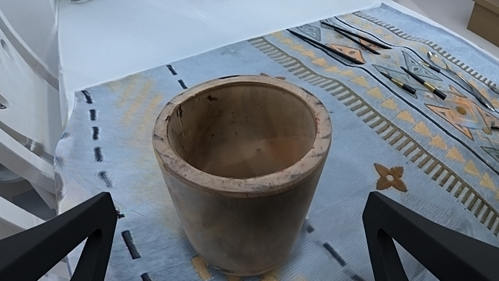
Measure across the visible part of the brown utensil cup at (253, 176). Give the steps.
Actual size ≈ 8.8 cm
Endpoints: (152, 141), (313, 197)
Size in pixels = √((313 − 152)² + (197 − 141)²) = 170 px
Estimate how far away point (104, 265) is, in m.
0.090
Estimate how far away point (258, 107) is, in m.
0.197
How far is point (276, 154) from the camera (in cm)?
21.6
